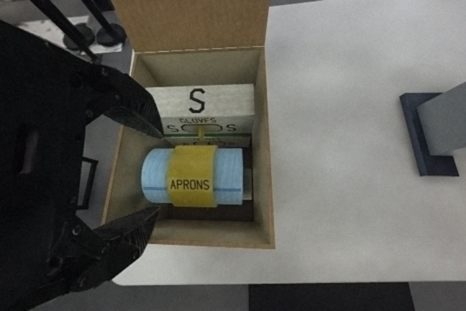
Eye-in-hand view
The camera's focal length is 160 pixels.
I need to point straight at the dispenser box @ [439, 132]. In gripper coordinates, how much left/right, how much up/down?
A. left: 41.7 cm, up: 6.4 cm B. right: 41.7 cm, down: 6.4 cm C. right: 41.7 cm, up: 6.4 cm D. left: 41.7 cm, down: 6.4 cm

C

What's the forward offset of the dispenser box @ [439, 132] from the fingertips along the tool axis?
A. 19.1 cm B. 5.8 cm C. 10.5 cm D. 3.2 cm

C

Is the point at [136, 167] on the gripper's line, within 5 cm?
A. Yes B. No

A

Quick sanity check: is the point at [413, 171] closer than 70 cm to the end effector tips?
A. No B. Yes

B

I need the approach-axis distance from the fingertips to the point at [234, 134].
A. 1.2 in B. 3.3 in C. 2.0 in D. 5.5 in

C

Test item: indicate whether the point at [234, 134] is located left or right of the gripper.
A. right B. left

A

